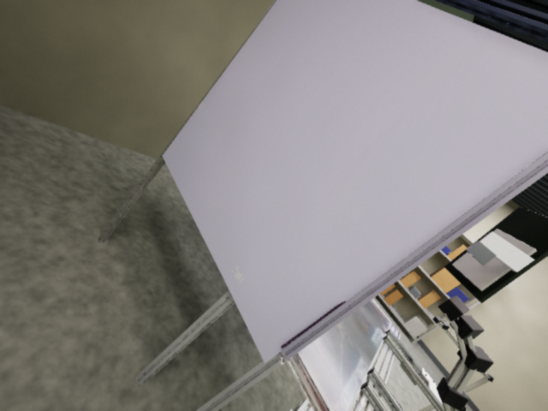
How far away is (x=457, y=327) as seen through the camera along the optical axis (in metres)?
0.608

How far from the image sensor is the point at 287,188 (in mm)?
800

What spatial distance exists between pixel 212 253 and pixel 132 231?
100.9cm

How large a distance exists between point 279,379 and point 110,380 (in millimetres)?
1046

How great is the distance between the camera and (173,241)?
6.048ft

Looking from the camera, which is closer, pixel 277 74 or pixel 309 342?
pixel 309 342

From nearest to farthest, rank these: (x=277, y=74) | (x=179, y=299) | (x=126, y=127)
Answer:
1. (x=277, y=74)
2. (x=179, y=299)
3. (x=126, y=127)

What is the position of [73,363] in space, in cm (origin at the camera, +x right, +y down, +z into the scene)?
(-79.0, 62.1, 96.0)

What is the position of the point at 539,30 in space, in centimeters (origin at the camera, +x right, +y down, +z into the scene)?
(57.1, -37.6, 52.4)

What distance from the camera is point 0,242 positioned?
1071 mm

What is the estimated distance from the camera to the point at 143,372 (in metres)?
1.047

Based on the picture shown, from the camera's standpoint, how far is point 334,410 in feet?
2.229

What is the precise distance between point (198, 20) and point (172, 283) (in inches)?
75.83

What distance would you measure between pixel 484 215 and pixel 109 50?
2262 millimetres

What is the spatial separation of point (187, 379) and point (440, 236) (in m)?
1.318

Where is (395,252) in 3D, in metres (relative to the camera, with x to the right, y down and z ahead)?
(0.299, 0.115, 0.602)

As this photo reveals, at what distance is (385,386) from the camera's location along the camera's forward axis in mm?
926

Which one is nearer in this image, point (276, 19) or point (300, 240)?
point (300, 240)

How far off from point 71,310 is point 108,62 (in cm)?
165.1

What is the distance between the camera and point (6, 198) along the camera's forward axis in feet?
4.001

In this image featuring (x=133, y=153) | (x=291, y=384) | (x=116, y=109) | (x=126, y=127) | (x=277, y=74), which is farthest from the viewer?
(x=133, y=153)

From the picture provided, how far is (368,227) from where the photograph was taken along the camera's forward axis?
0.646 meters

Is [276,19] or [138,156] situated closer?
[276,19]
